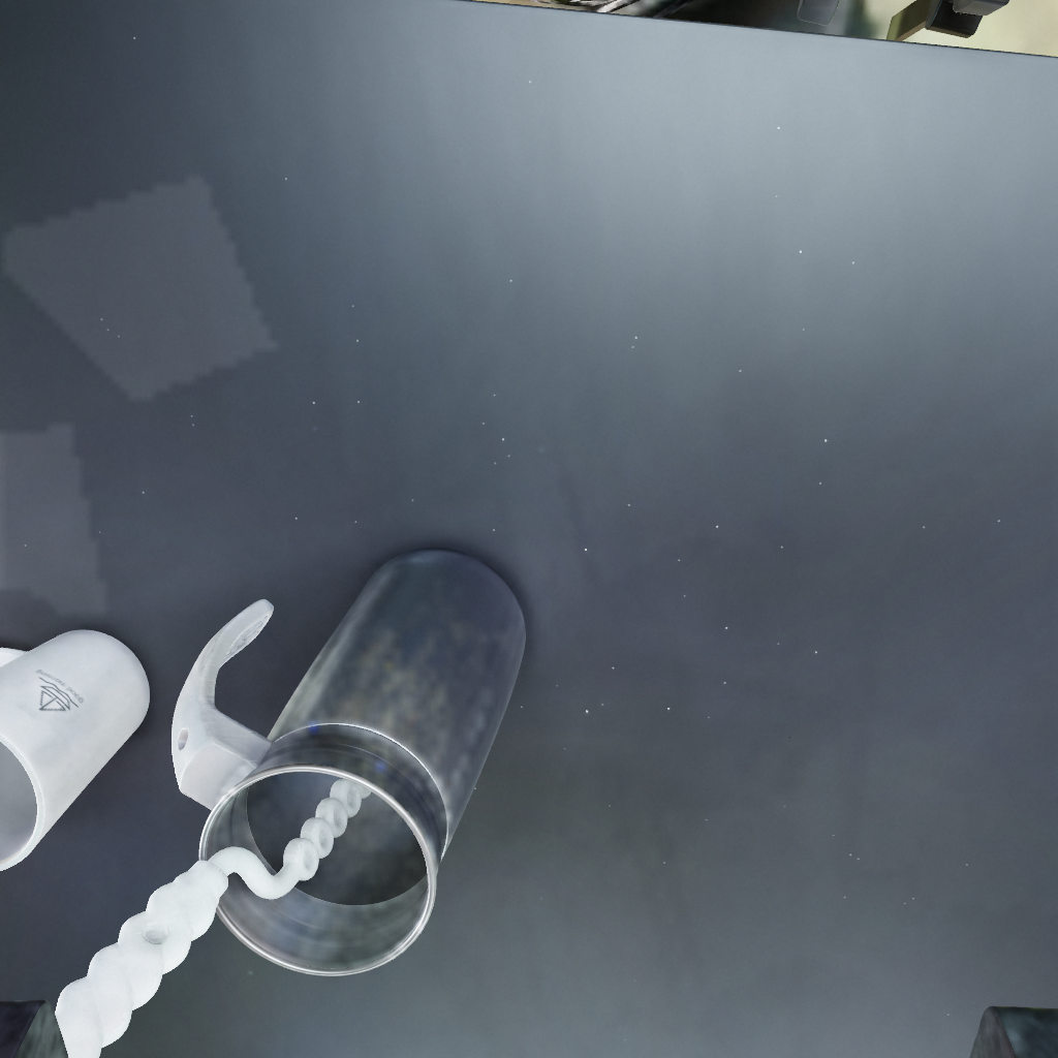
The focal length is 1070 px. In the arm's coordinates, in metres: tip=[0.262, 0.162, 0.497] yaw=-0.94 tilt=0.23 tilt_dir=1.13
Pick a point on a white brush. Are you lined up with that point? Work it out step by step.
White brush: pixel (147, 951)
Going straight down, the gripper lands at: (624, 371)
Error right in the picture ≈ -0.137 m
Error up in the picture ≈ -0.144 m
Picture right, in the arm's axes = (cos(yaw), sin(yaw)) = (cos(-0.94), sin(-0.94)) = (0.590, -0.808)
Picture up, in the arm's axes = (-sin(yaw), cos(yaw)) = (0.808, 0.590)
Move = error right · picture right + error up · picture up = -0.137 · (0.590, -0.808) + (-0.144) · (0.808, 0.590) = (-0.197, 0.026) m
Target = tip + move = (0.262, 0.162) + (-0.197, 0.026) = (0.065, 0.188) m
Distance to move = √((-0.197)² + 0.026²) = 0.199 m
Lined up (within 0.02 m)? 0.199 ≥ 0.02, so no
